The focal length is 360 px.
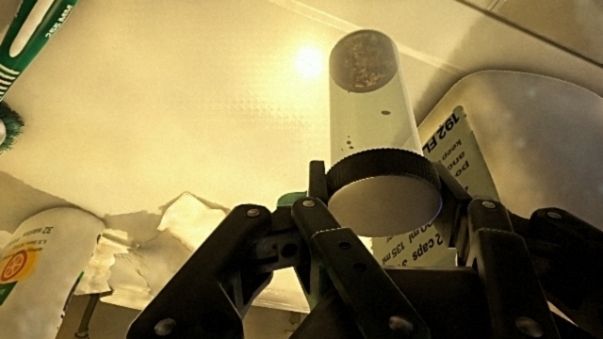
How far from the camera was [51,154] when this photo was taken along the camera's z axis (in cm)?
37.6

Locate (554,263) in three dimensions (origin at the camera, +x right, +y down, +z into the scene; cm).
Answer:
(8.1, 3.0, 11.5)

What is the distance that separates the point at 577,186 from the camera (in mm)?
209

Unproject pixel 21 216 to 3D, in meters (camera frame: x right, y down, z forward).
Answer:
(-0.372, 0.062, 0.472)

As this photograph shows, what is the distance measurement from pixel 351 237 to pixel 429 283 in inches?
0.89

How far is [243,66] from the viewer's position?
0.287m

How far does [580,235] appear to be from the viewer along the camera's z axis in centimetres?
10.5

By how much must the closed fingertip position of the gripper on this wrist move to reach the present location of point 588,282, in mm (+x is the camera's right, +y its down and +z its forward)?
(56, 31, -58)

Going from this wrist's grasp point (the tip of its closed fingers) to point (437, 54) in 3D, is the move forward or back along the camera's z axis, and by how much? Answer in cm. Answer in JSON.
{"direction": "forward", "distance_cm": 10.1}

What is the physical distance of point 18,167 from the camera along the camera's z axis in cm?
39.3

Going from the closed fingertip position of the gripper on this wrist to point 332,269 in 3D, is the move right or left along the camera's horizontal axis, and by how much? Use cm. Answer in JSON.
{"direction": "left", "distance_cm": 2.6}

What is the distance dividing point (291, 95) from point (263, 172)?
0.367ft

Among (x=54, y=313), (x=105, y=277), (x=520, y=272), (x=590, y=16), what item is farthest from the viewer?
(x=105, y=277)

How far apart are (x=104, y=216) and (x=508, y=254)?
0.491 metres

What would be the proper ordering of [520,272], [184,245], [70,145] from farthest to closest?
[184,245], [70,145], [520,272]

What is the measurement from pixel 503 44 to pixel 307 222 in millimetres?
239

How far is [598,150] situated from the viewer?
233 millimetres

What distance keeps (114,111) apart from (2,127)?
9.2 cm

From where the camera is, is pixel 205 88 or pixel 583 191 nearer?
pixel 583 191

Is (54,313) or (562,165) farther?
(54,313)

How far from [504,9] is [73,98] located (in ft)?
1.155

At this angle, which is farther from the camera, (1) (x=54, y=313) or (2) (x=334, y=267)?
(1) (x=54, y=313)

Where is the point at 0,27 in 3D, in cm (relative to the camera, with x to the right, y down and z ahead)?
(-22.4, -10.6, 26.5)

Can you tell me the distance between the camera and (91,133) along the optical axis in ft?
1.146

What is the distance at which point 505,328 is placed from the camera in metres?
0.070

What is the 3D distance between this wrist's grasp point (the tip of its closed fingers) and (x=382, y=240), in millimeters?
200

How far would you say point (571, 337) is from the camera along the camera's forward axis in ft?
0.255
